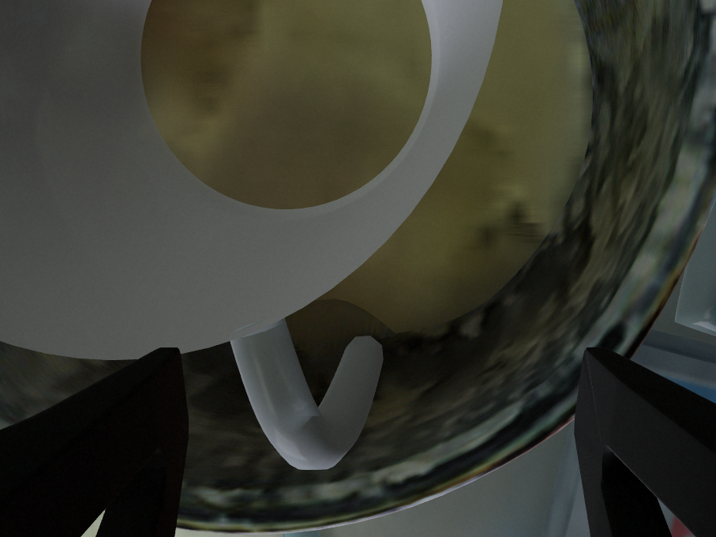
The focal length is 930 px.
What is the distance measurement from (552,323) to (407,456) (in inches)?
2.57

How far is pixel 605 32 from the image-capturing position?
0.981ft

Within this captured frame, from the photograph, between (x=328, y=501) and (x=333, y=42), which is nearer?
(x=328, y=501)

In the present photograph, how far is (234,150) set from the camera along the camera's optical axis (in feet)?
1.103

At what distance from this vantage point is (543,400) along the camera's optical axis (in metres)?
0.219

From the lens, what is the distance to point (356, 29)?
1.070 feet

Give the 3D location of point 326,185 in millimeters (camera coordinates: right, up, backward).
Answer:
(-11, 30, -333)

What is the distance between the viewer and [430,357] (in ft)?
1.053

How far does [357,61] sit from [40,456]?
0.265m

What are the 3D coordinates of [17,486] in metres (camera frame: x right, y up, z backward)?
(-0.026, -0.017, -0.072)

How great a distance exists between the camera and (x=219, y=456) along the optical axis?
260mm

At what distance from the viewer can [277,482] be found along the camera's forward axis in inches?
9.47

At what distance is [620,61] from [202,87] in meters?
0.145

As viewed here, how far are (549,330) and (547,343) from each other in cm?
1.3

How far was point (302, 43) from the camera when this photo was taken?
12.96 inches

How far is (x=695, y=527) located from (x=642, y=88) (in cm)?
20.7

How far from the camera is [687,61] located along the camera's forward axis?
0.735ft

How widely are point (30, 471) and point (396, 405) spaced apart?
22.3cm

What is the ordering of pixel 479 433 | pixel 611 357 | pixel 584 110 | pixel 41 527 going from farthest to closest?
1. pixel 584 110
2. pixel 479 433
3. pixel 611 357
4. pixel 41 527

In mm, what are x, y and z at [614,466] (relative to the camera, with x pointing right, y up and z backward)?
(31, -24, -113)

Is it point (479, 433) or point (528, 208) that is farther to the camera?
point (528, 208)

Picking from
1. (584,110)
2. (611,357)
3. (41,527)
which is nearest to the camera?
(41,527)

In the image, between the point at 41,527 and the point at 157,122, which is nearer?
the point at 41,527
